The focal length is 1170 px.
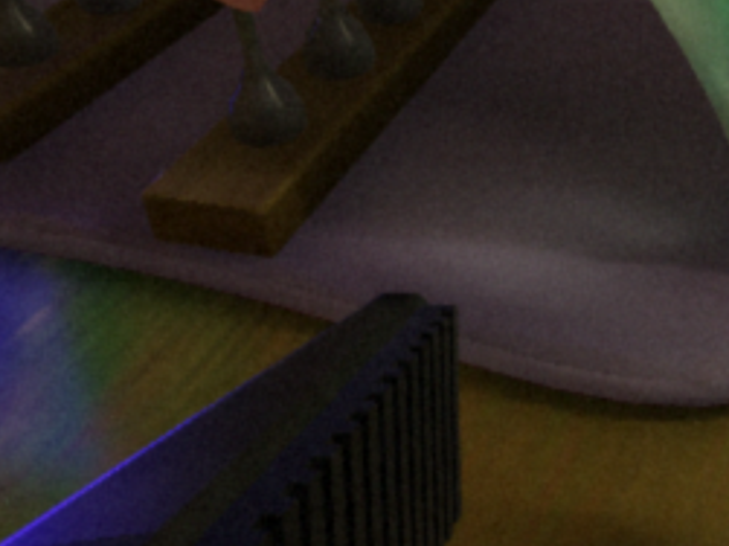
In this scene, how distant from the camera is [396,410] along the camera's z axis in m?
0.08

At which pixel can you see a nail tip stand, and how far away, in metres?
[262,103], 0.164 metres

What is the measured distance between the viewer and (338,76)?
7.12 inches

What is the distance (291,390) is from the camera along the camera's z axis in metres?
0.08

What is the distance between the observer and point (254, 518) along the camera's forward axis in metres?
0.06

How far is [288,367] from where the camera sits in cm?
8.4

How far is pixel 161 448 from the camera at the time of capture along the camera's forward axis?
68mm

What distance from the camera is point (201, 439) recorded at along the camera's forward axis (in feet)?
0.23
